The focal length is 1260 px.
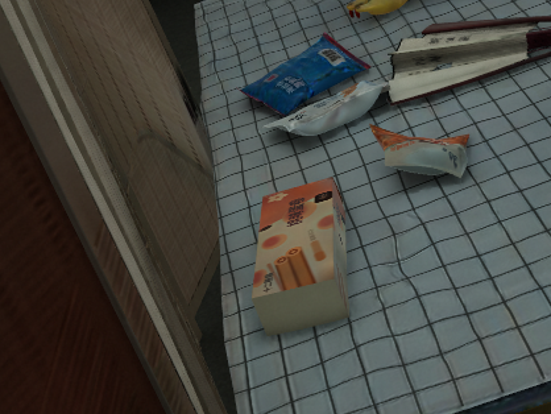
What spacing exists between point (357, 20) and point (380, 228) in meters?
0.65

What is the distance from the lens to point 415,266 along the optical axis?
1325 millimetres

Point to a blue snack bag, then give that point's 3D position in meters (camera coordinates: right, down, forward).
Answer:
[311, 69], at (0.051, -0.195, 1.788)

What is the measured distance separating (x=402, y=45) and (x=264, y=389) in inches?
27.70

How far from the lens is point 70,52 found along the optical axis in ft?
8.09

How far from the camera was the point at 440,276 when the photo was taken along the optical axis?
50.78 inches

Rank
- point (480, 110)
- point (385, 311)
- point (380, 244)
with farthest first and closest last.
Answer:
point (480, 110) → point (380, 244) → point (385, 311)

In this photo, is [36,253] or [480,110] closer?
[36,253]

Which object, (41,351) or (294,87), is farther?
(294,87)

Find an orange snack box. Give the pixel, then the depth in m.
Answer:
(313,210), 1.395 m

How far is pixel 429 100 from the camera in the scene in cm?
165.1

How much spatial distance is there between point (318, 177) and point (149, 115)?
1.23 meters

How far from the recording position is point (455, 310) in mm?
1233

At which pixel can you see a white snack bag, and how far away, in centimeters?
[346,104], 164.2 centimeters

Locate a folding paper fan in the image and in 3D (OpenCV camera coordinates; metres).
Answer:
(458, 41), at (0.250, -0.227, 1.728)

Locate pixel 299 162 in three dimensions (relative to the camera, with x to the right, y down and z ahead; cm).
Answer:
(3.1, -5.7, 162.1)

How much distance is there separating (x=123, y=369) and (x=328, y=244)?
0.34m

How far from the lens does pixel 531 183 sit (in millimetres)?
1389

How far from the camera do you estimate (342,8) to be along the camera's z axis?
204.4 centimetres

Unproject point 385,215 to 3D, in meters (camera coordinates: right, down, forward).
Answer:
(0.125, 0.010, 1.435)

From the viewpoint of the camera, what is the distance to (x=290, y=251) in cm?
133.6
